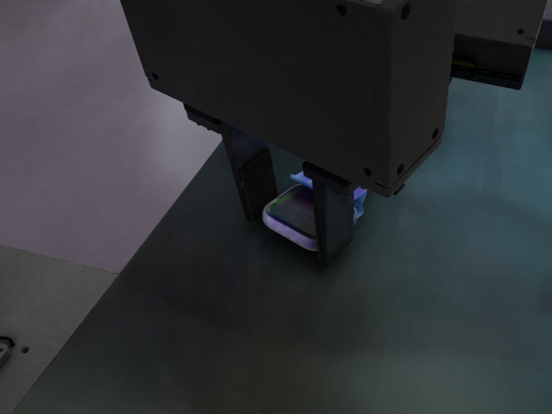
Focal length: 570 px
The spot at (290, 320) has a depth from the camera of 12 in.
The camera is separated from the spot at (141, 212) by 62 in.
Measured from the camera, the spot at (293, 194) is 14 in away.
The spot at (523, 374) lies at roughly 11 in from the camera.
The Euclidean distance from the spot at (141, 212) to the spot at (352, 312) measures 52 in.
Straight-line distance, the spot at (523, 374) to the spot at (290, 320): 5 in.
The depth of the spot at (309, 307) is 12 in.
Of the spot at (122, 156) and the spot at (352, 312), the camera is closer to the spot at (352, 312).
